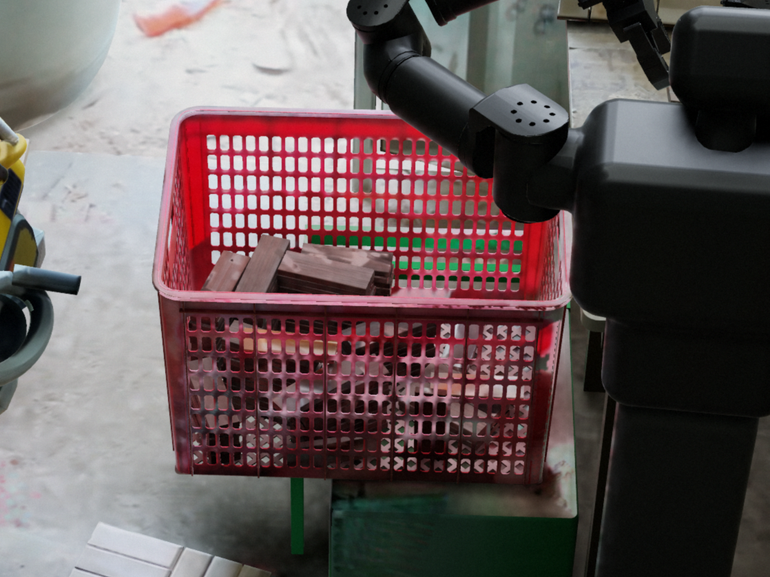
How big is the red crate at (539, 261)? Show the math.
Real size ≈ 59.0 cm
Edge pixels: (155, 289), (569, 301)
Apparent size = √((569 − 155)² + (301 − 289)²) = 414 px
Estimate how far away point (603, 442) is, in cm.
362.8
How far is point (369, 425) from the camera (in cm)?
387.9
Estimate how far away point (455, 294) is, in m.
4.103
